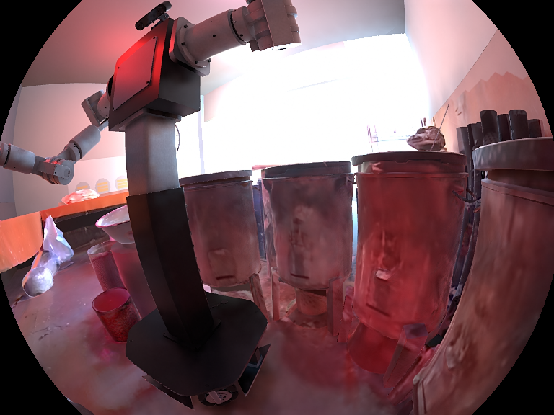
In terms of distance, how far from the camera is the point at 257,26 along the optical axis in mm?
309

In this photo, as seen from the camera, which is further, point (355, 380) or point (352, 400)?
point (355, 380)

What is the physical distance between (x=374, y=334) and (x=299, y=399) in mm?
374

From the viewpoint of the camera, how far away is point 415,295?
40.6cm

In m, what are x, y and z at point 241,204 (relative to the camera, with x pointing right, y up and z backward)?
(-0.156, 0.014, -0.850)

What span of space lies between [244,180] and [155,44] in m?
0.663

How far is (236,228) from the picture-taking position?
0.841 m

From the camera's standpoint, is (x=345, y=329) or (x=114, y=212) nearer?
(x=345, y=329)

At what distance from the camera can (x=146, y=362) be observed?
15.68 inches

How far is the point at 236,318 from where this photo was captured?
2.204 feet

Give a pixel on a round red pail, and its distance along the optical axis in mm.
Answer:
(120, 319), 679 mm

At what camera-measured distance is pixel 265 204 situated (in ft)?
4.386

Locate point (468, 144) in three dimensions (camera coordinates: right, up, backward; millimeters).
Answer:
(983, 324, -624)

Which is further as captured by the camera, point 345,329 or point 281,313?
point 281,313

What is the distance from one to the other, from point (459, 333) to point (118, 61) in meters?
1.115

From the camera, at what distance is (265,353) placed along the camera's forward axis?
60.7cm

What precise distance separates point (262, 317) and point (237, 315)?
10.3cm

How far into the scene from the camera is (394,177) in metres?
0.392
